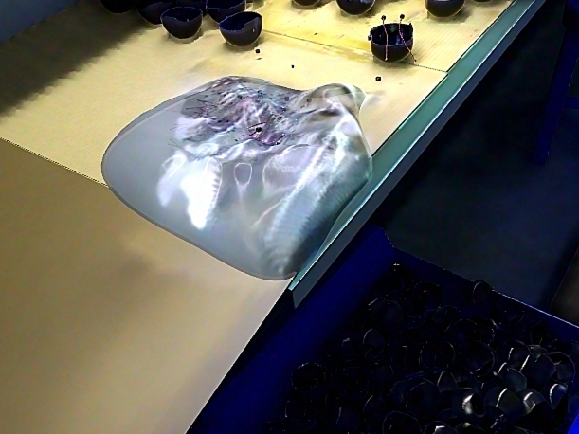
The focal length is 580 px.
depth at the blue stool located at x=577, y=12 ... 140.0 cm
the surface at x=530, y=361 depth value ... 73.1 cm
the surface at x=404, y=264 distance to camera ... 91.2 cm
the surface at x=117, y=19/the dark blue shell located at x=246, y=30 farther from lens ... the surface at x=117, y=19
